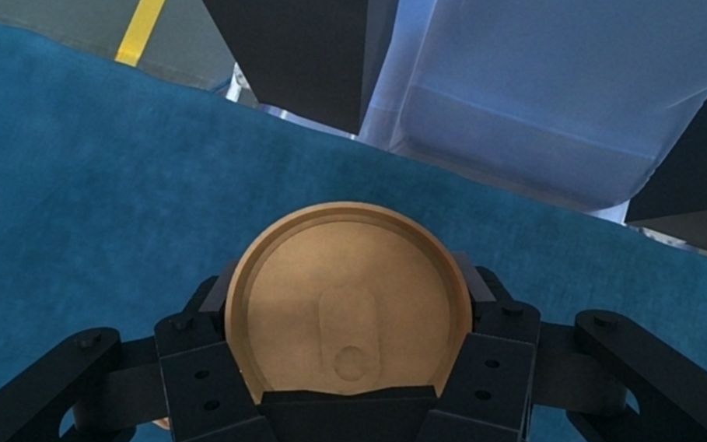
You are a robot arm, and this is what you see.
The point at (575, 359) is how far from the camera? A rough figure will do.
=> 0.10 m
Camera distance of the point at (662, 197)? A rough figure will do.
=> 0.57 m
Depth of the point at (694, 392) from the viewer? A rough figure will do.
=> 0.08 m
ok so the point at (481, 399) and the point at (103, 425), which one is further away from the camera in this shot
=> the point at (103, 425)
